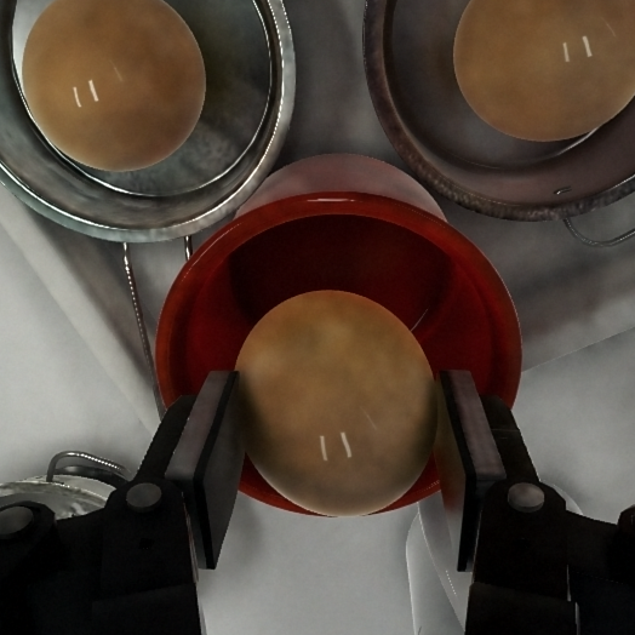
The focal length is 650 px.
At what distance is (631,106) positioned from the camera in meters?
0.205

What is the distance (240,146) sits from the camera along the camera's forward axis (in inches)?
8.55

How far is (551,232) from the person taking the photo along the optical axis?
0.227 meters

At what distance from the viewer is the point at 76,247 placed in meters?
0.220

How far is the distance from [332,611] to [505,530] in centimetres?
24.7

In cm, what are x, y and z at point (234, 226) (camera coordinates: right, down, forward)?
(-1.8, -2.0, 14.6)

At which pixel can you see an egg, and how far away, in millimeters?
(364, 396), 119 millimeters

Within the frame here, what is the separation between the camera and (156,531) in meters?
0.093

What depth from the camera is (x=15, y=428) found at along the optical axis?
0.275 metres

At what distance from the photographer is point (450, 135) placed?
21.4 centimetres

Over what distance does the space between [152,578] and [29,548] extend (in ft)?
0.063

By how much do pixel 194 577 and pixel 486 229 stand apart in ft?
0.570

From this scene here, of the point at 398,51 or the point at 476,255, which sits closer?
the point at 476,255

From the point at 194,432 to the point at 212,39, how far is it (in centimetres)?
13.8

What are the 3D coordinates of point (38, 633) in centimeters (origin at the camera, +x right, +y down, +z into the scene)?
(-4.1, 4.6, 9.7)

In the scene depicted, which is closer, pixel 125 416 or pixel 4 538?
pixel 4 538

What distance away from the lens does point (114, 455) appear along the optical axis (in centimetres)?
27.9

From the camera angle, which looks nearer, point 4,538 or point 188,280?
point 4,538
